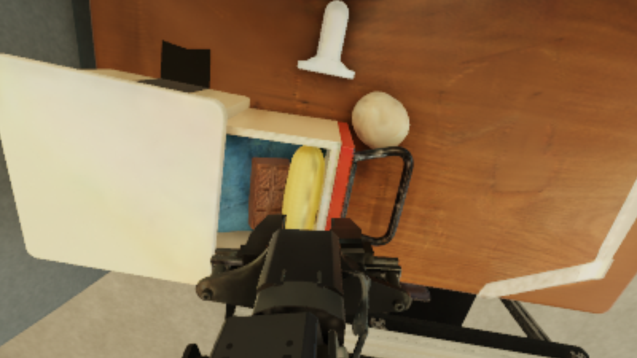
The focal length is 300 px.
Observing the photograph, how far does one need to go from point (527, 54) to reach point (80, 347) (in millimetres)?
1916

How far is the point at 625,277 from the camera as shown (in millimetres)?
341

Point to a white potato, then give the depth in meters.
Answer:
[382,118], 0.249 meters

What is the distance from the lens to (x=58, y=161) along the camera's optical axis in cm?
19.7

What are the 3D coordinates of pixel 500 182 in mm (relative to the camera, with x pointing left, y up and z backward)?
(-183, -4, -303)

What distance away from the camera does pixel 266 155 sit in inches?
10.25

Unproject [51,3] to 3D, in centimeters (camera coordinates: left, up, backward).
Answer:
(22.8, 14.9, -25.2)

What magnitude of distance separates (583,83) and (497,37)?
0.090 metres

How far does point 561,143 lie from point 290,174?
260mm

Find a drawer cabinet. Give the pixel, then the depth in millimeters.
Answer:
(131,179), 201 millimeters

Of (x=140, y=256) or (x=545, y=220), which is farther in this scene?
(x=545, y=220)

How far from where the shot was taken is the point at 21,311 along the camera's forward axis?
0.892 ft

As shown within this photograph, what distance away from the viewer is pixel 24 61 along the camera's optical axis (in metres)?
0.176

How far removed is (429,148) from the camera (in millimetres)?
292

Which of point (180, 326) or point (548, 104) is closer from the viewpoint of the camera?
point (548, 104)

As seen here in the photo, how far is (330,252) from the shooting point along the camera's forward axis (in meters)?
0.113

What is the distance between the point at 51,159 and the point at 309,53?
8.23 inches

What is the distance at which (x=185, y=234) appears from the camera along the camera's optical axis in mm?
216
